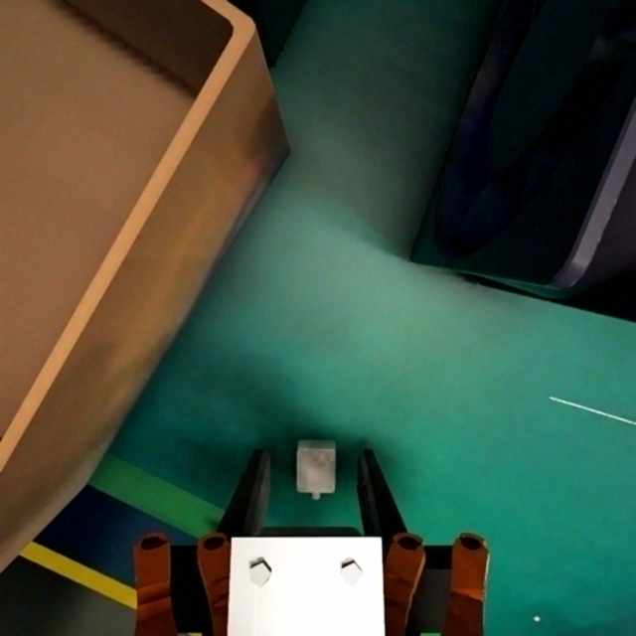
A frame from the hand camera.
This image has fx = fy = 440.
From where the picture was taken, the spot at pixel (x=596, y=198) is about 7.5 centimeters away.
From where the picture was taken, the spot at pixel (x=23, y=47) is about 19.0 centimeters away.
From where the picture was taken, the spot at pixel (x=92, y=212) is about 20.1 centimeters away.
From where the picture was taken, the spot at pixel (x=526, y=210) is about 9.9 centimeters away.
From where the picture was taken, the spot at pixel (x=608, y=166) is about 7.4 centimeters away.
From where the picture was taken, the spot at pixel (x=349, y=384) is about 21.8 centimeters away.
